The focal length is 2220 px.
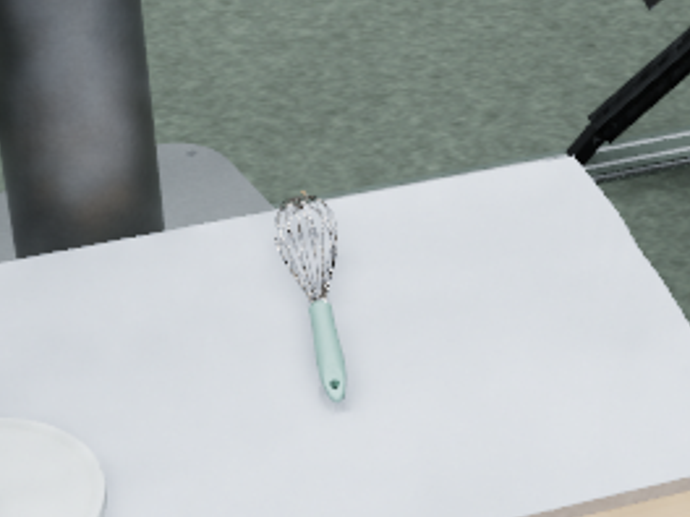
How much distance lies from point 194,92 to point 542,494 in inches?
72.97

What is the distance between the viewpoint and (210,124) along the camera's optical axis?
355.8cm

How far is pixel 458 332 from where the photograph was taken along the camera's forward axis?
2.075 metres

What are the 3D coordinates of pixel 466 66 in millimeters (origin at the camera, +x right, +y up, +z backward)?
(201, 318, -3675)

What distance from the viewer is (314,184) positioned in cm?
341.1

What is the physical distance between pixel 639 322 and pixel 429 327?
0.646ft

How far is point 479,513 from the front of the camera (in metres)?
1.875

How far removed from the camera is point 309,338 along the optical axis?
2077 mm

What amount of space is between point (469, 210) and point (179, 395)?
1.276 ft

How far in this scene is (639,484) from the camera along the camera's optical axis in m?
1.895

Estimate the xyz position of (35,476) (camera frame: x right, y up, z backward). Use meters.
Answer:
(-0.261, -0.185, -1.921)

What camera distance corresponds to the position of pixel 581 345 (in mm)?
2052

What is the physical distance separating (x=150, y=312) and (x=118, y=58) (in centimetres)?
25.9

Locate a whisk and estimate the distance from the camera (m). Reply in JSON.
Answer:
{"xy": [325, 338], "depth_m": 2.037}

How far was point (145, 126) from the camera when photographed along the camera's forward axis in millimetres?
2270
